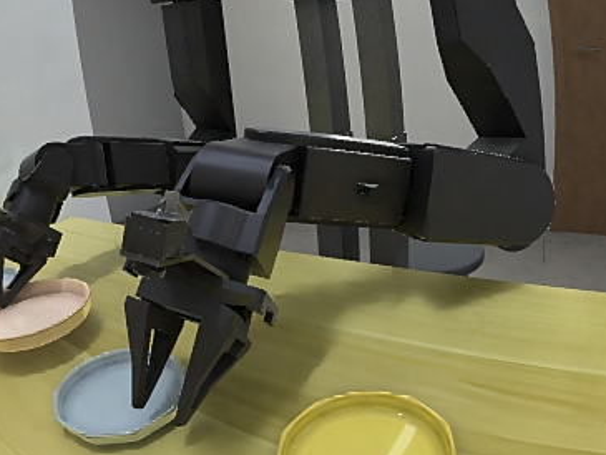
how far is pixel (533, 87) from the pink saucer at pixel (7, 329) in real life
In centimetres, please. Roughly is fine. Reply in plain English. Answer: Best guess: 59 centimetres.
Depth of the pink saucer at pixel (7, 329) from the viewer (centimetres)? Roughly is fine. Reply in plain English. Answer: I'd say 36 centimetres.
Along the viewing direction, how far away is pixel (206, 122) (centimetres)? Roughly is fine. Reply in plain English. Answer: 71 centimetres or so.
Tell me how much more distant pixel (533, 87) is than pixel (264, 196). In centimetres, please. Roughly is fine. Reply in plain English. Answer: Pixel (533, 87) sits 10 centimetres further back.
